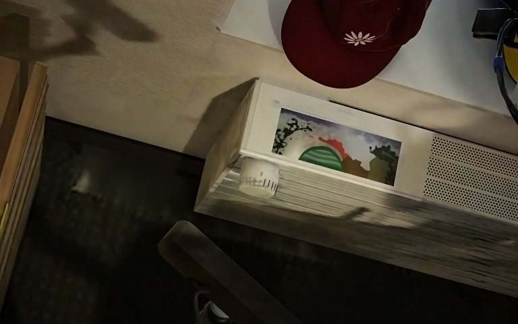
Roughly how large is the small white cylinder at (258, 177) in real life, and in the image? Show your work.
Real size: about 6.1 cm
Edges: (240, 173), (277, 182)
Size in pixels = sqrt((277 - 240)^2 + (182 - 173)^2) = 38 px
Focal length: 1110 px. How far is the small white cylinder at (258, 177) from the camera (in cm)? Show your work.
Depth = focal length * real size / size in pixels = 1110 * 6.1 / 38 = 178.2 cm
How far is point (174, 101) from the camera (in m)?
1.959
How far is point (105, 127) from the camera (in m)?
2.192
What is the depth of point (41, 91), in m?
1.564
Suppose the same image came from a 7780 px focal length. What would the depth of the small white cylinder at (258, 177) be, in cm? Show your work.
Depth = focal length * real size / size in pixels = 7780 * 6.1 / 38 = 1248.9 cm
